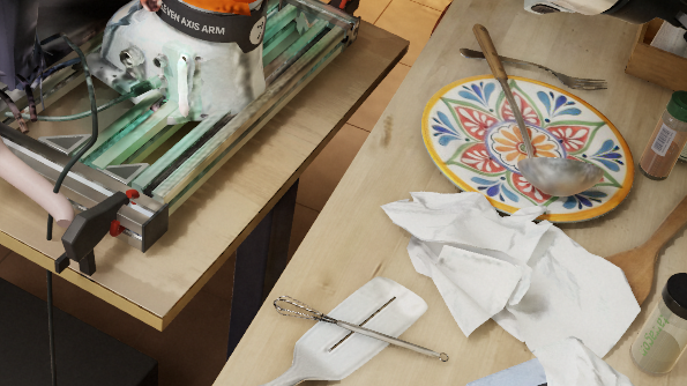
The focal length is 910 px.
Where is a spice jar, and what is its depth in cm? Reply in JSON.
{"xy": [658, 342], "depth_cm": 87.3}
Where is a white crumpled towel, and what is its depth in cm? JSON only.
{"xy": [465, 228], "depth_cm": 95.3}
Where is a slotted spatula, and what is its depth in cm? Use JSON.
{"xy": [350, 357], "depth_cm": 84.7}
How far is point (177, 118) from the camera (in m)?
1.061
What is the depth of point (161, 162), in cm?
99.3
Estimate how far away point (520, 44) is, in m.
1.294
